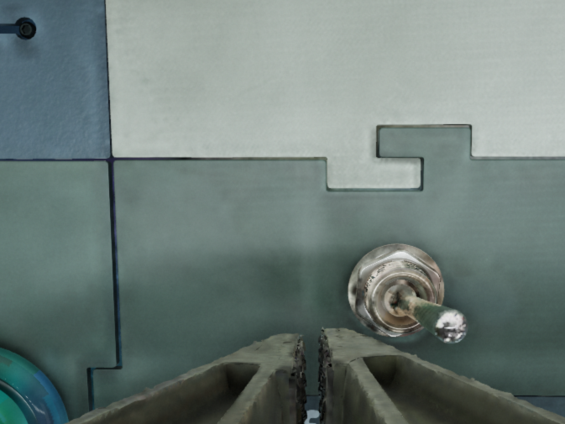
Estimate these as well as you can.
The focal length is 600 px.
- Estimate the camera's range to the spot at pixel (401, 420). I need it in centimeters.
= 4.9
- Is the spot at pixel (321, 217) less than 20 centimeters away from where the picture was taken? True or false?
= True
- What's the range from the camera to the spot at pixel (545, 135) (centimeters)?
= 10.1
